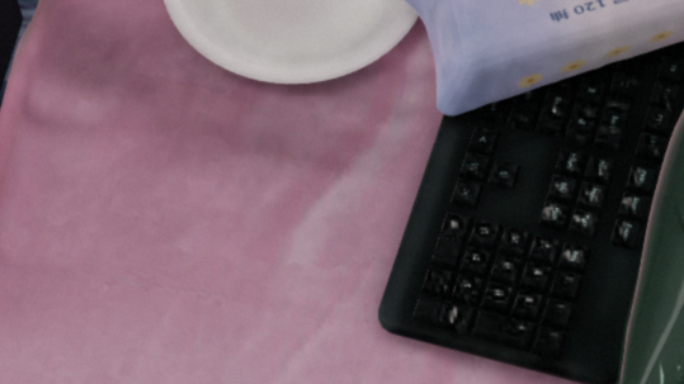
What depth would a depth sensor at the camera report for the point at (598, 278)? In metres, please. 1.22 metres.
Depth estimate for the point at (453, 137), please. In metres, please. 1.27 metres.
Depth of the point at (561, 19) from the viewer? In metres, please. 1.23 metres.
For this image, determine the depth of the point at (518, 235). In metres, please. 1.23 metres.
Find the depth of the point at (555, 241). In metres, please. 1.22 metres.
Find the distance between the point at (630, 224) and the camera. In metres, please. 1.23 metres.
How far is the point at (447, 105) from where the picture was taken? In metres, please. 1.26 metres.
